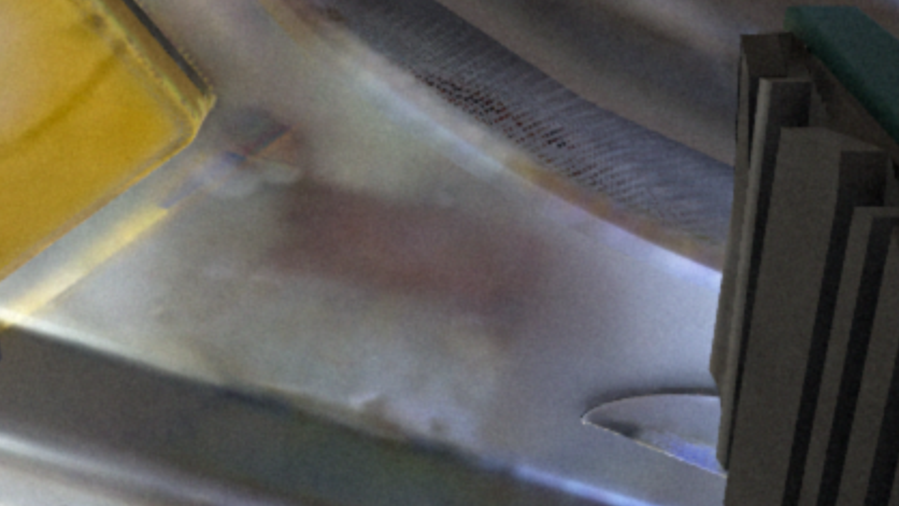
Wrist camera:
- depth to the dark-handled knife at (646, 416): 0.241 metres
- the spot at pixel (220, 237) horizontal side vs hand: left
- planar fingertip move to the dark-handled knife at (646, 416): 0.051 metres to the right, then 0.107 metres down
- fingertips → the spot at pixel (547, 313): 0.164 metres
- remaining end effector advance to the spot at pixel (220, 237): 0.137 metres
